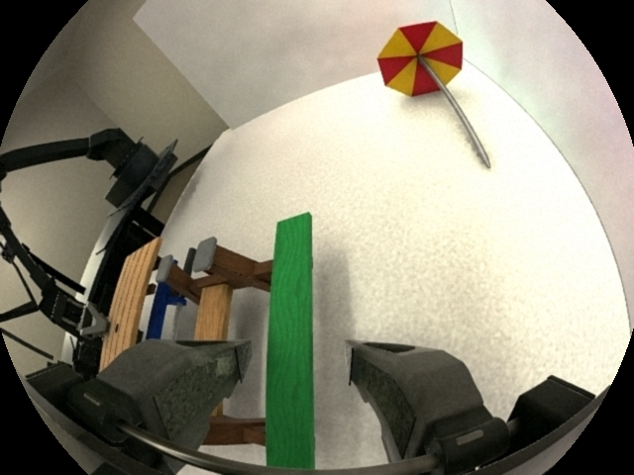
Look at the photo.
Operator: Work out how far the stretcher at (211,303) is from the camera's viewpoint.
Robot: 0.174 m, roughly.
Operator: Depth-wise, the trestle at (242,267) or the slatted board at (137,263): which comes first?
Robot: The trestle, it seems.
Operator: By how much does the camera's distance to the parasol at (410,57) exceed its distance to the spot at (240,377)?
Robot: Something like 0.136 m.
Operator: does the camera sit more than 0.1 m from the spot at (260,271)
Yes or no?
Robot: yes
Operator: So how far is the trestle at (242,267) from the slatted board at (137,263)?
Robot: Around 0.140 m, point to point.
